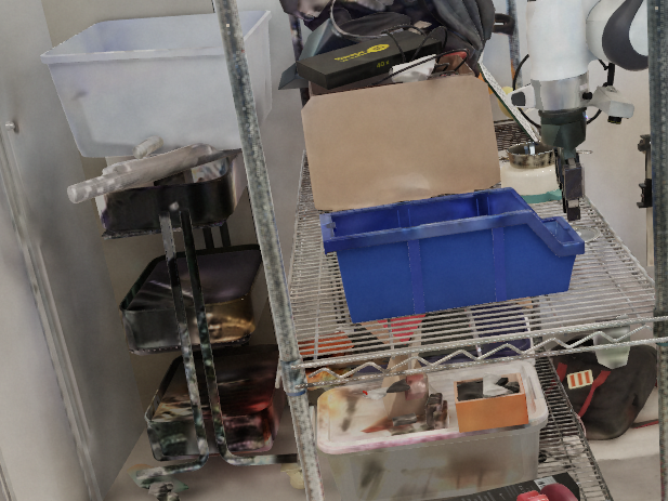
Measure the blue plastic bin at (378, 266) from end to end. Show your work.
True span ≈ 34.2 cm
Endpoints: (340, 268), (577, 233)
Apparent span = sqrt((577 - 340)^2 + (268 - 233)^2) = 240 px
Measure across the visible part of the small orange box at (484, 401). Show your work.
True span ≈ 13.3 cm
Endpoints: (455, 405), (526, 396)
Apparent span = sqrt((526 - 455)^2 + (405 - 396)^2) = 72 px
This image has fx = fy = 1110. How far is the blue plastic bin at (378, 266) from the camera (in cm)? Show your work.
Distance from the camera = focal length * true span / apparent span = 1110 * 34.2 / 240 = 158.2 cm
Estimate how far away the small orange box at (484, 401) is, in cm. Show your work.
Distance from the camera = focal length * true span / apparent span = 1110 * 13.3 / 72 = 205.0 cm
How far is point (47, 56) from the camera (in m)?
2.282
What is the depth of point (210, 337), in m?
2.508
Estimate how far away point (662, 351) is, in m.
1.491
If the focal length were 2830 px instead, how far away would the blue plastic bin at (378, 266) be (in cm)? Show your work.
Distance from the camera = focal length * true span / apparent span = 2830 * 34.2 / 240 = 403.3 cm
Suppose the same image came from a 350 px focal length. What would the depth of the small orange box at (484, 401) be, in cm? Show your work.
Distance from the camera = focal length * true span / apparent span = 350 * 13.3 / 72 = 64.7 cm
